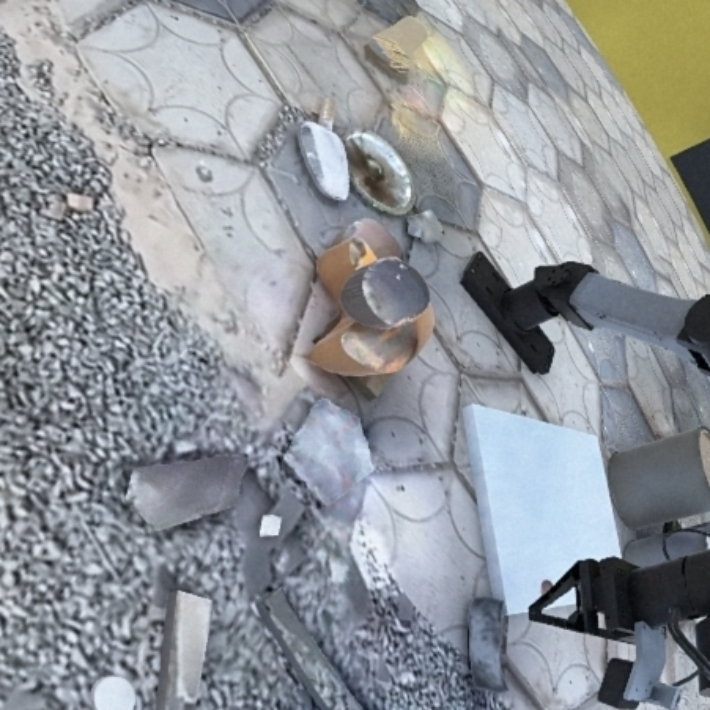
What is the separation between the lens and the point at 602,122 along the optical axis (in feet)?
6.301

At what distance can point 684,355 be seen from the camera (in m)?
0.614

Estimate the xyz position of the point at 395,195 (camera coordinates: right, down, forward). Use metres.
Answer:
(0.050, -0.216, 0.832)

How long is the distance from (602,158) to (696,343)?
1.375 meters

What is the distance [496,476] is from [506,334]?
0.242 meters

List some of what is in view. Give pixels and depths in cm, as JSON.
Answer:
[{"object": "flat grey scrap", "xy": [178, 495], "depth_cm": 46.2}, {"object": "dark grey curved sheet", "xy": [485, 616], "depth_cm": 62.1}]

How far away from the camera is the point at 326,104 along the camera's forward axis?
778 mm

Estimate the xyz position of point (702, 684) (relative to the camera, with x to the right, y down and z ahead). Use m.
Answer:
(0.262, 0.243, 0.372)

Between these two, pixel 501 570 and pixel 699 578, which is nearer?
pixel 699 578

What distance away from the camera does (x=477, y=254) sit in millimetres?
877

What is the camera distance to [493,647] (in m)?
0.609

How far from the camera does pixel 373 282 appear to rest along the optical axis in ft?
1.858

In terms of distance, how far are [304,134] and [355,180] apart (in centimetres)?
9.2

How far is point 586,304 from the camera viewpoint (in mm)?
736

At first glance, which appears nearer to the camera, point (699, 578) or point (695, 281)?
point (699, 578)

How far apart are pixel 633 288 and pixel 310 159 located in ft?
1.327

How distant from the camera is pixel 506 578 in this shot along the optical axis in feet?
2.147
